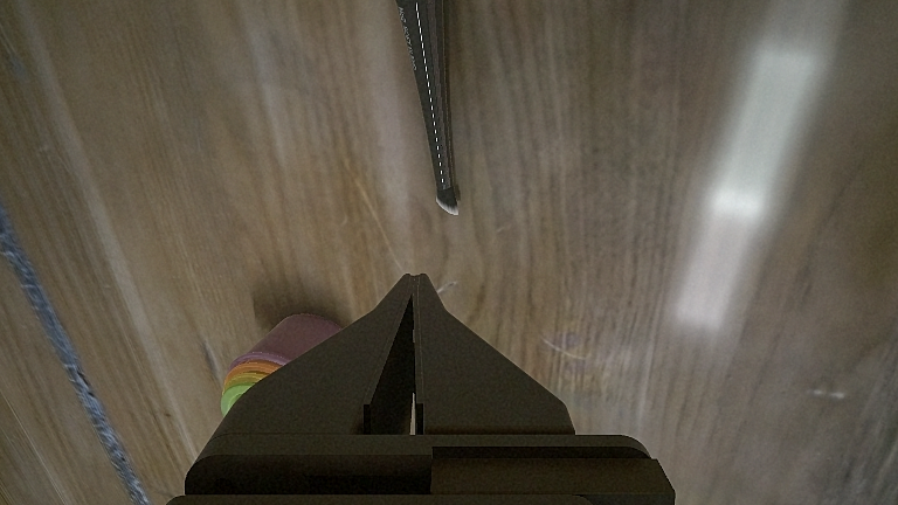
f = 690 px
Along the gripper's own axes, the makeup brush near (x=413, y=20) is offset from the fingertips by 4mm left, 71mm up and 74mm forward.
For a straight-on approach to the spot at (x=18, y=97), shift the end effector 203mm left and 44mm up.
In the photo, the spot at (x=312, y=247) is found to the left of the gripper.
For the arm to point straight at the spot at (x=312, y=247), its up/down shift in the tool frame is 24mm down.
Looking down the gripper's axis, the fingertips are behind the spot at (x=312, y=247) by 151mm.
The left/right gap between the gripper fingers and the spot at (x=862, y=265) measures 149mm right.
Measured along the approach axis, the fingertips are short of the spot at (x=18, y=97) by 182mm.
